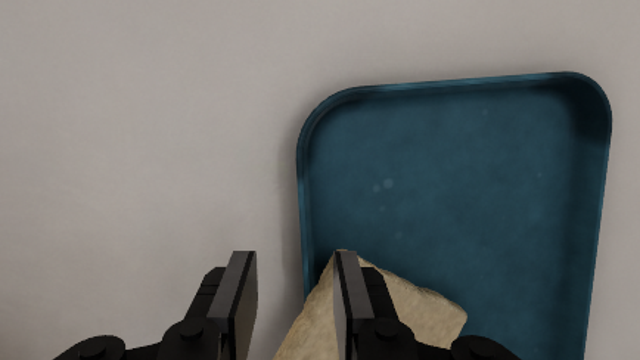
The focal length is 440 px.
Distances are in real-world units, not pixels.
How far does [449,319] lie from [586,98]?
140 mm

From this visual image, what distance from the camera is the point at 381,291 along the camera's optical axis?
0.12 meters

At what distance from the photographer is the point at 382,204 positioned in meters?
0.24

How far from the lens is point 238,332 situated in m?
0.11

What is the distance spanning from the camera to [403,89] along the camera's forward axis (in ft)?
0.66

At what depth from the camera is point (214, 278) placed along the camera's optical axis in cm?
12.7

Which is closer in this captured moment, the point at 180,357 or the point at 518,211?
the point at 180,357

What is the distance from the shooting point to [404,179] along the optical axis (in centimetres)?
23.5

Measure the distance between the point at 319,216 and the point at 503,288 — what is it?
12.6 centimetres

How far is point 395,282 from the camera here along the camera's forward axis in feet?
0.74

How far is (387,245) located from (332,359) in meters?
0.07

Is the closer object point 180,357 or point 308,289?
point 180,357

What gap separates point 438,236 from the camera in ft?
0.82

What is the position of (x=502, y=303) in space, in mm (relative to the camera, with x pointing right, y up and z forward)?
(110, -74, 273)

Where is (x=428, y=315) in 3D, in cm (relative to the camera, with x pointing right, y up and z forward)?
(5.8, -7.2, 24.3)

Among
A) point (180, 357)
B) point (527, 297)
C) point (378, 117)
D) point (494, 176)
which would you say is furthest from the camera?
point (527, 297)

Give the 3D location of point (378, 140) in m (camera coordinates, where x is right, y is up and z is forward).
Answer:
(0.030, 0.020, 0.225)

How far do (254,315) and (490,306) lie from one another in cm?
18.6

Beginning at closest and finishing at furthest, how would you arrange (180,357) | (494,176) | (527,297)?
(180,357) < (494,176) < (527,297)

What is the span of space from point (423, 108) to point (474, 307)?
0.13m

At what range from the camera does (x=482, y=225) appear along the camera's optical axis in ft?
0.83

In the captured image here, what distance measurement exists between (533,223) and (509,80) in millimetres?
94

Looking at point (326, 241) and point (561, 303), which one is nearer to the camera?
point (326, 241)
